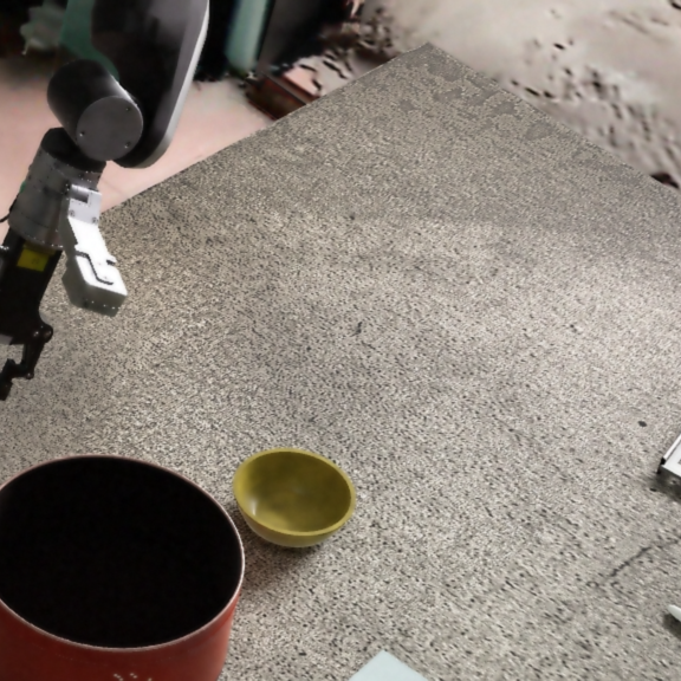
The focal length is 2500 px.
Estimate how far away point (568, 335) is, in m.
2.350
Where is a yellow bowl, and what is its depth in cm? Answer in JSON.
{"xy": [302, 490], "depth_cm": 213.5}
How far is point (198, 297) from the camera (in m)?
2.323
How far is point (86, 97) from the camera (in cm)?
201.0
